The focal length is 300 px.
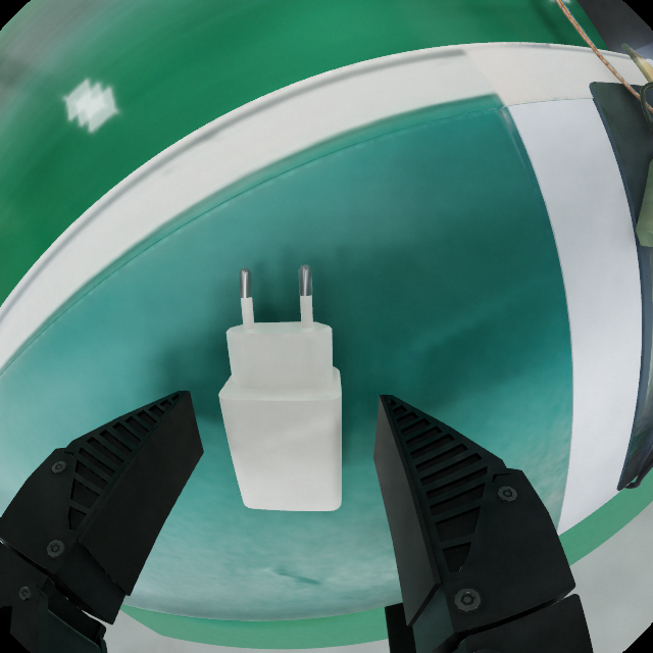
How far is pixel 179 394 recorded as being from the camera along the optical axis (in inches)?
3.64

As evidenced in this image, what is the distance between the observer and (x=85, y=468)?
2.13 inches

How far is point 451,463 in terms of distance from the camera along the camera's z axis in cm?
6.2

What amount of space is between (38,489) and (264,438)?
7.0 centimetres

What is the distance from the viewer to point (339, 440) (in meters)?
0.093

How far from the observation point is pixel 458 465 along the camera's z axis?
2.48 inches

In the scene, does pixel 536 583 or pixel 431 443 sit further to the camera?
pixel 431 443

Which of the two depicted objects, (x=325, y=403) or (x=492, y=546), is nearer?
(x=492, y=546)

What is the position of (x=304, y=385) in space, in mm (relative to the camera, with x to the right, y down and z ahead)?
(-7, 18, 92)

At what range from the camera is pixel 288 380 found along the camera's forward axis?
0.092 meters

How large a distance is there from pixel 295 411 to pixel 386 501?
0.039 metres

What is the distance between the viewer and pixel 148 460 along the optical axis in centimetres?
6.6

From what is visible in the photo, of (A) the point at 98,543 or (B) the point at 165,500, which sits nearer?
(A) the point at 98,543

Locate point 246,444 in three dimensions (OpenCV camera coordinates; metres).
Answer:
(-0.026, 0.038, 0.092)

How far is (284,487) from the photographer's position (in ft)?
0.318

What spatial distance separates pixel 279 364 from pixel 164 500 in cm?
5.5

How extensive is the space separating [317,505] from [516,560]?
7.9 cm
